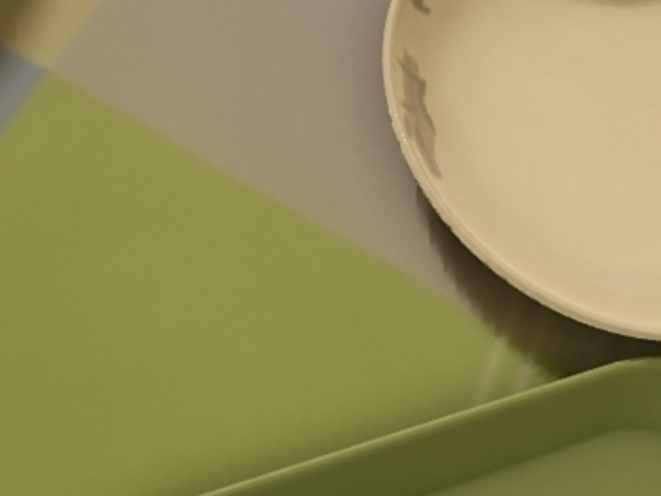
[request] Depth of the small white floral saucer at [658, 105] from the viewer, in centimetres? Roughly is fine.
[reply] Estimated at 22 cm.
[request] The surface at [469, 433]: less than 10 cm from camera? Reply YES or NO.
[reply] NO
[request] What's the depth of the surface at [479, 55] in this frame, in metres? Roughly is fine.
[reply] Maybe 0.22 m.
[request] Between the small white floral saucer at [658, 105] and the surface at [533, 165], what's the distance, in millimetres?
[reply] approx 34 mm
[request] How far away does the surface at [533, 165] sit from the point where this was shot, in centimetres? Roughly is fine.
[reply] Somewhere near 21 cm.
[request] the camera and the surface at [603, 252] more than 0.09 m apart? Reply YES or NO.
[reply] YES
